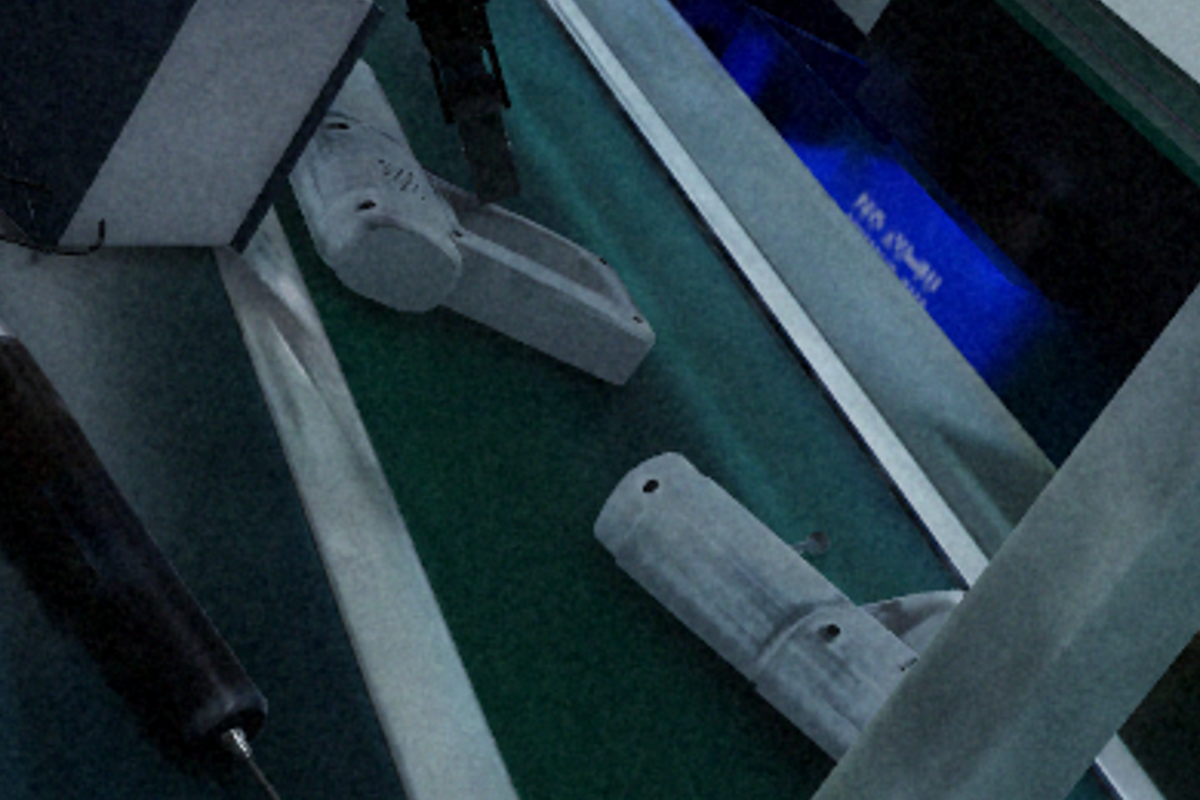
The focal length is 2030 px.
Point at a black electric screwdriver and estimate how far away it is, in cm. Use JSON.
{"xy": [69, 506], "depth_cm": 68.9}
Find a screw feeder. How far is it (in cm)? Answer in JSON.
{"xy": [60, 103], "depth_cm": 87.0}
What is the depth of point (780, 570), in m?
0.933
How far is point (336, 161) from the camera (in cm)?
105.8
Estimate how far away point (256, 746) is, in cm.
68.8
